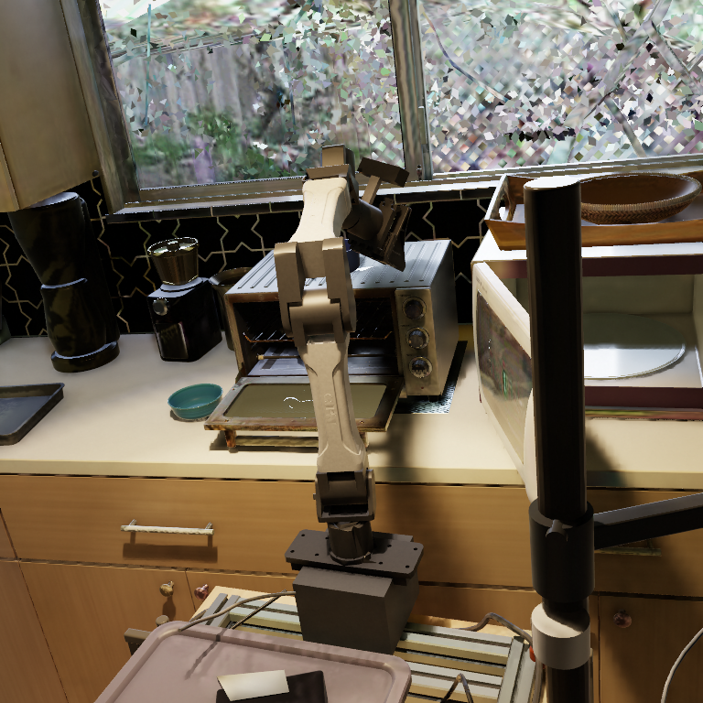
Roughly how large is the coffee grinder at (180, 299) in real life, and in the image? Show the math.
Physical span ≈ 29.8 cm
Edges: (166, 240), (195, 361)
Span in the image = √((195 - 166)² + (361 - 240)²) = 124 px
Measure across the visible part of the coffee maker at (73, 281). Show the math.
Physical span ≈ 16.0 cm
Edges: (40, 291), (104, 272)
Span in the image = √((104 - 40)² + (291 - 272)²) = 67 px
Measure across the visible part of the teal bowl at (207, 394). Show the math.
Physical span ≈ 10.6 cm
Edges: (171, 408), (222, 395)
Span in the image = √((222 - 171)² + (408 - 395)²) = 53 px
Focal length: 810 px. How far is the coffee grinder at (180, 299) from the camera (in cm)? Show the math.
Distance = focal length · physical span / span in the image = 810 · 29.8 / 124 = 194.7 cm
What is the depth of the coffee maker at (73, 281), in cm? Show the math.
Distance = focal length · physical span / span in the image = 810 · 16.0 / 67 = 193.4 cm
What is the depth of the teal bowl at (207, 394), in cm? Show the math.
Distance = focal length · physical span / span in the image = 810 · 10.6 / 53 = 162.0 cm
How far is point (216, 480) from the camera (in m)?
1.53
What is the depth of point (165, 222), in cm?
205.4
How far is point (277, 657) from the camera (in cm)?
96.5
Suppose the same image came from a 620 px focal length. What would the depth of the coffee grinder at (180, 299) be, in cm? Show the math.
Distance = focal length · physical span / span in the image = 620 · 29.8 / 124 = 149.0 cm
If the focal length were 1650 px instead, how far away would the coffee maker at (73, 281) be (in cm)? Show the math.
Distance = focal length · physical span / span in the image = 1650 · 16.0 / 67 = 394.0 cm
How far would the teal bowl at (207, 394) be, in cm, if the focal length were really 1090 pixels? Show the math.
Distance = focal length · physical span / span in the image = 1090 · 10.6 / 53 = 218.0 cm
